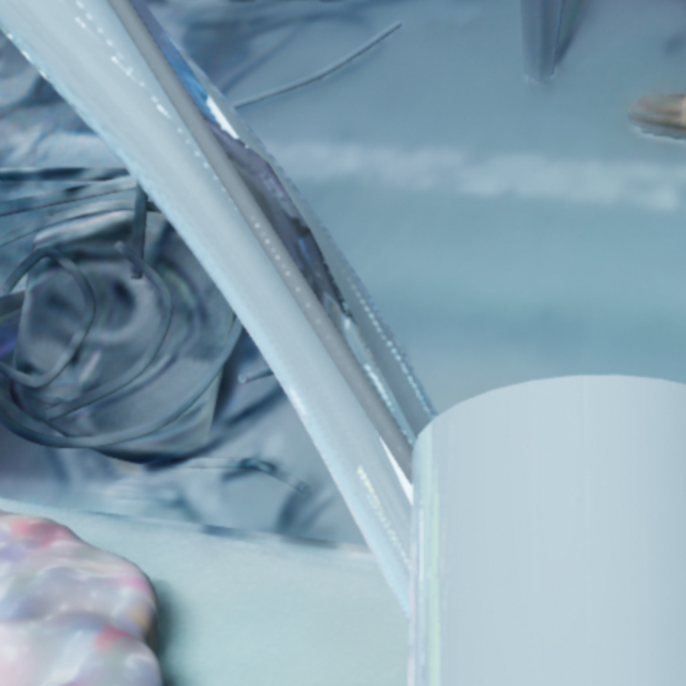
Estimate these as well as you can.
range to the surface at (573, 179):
1.91 m
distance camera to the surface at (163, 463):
1.59 m
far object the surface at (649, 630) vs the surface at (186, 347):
The surface at (186, 347)
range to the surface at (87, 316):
1.44 m
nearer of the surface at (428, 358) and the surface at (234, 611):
The surface at (234, 611)
